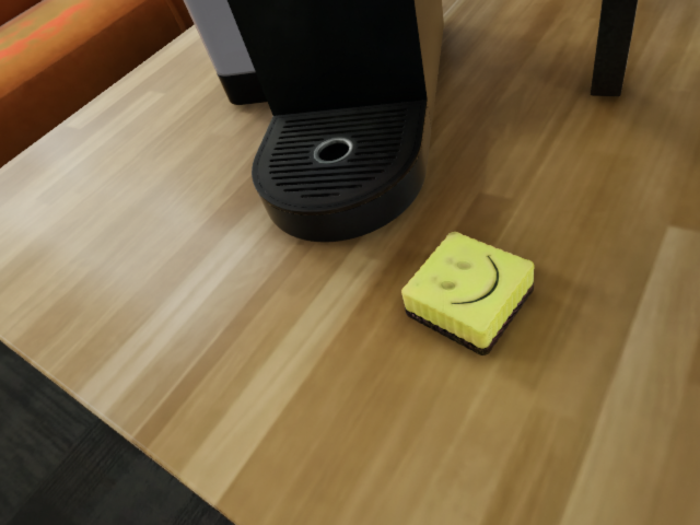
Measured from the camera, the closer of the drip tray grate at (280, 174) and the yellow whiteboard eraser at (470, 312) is the yellow whiteboard eraser.
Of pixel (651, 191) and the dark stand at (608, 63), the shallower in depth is pixel (651, 191).
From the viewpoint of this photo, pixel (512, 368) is 248 mm away.
